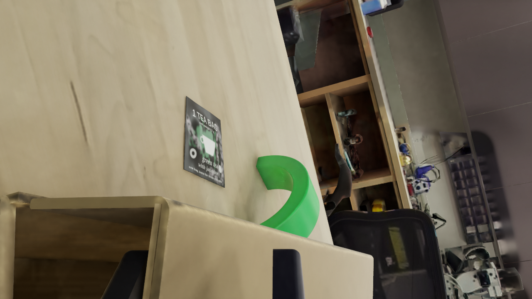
Question: How far are you from the dark tea packet @ (205,123)? Measure from the fingertips.
Answer: 32.4 cm.

Question: how far is the green arch block @ (291,179) in front of gripper along the direction its pointing
Answer: Still 37.5 cm.

Question: The gripper must shift which way to line up with the green arch block @ (291,179), left or right?
Answer: Right, I think.

Question: Which is the closer one to the gripper tips, pixel (80,298) or pixel (71,74)?
Answer: Pixel (80,298) is nearer.

Question: Which direction and how far sideways to align the fingertips with pixel (20,283)?
Answer: My estimate is 10.0 cm to the left.

Question: Pixel (20,283) - up or down from the gripper's centerline in the wrist image?
Answer: Nudge it down.

